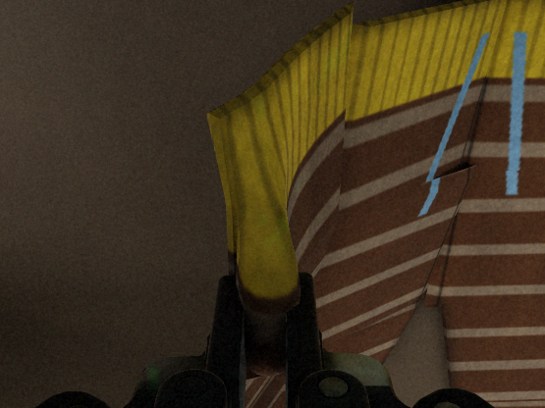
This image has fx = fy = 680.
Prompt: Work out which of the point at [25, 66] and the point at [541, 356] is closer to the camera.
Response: the point at [25, 66]

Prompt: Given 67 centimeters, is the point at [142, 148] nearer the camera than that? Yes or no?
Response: yes

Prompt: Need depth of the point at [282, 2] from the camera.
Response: ~25.2 centimeters

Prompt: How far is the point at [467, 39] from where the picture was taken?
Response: ~24.3 centimeters

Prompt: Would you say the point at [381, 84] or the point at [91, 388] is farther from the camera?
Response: the point at [91, 388]

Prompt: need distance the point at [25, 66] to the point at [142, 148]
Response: ~5.6 centimeters

